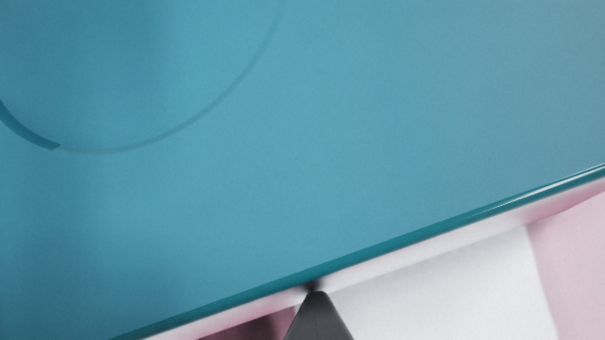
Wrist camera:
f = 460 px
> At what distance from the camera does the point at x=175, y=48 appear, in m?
0.097 m
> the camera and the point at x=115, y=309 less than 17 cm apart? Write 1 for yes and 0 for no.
1
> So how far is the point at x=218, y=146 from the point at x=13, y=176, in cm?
4.6 cm
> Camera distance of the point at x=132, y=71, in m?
0.098 m
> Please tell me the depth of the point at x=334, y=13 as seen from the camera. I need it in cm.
9.0 cm
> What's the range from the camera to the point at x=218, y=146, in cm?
8.8 cm
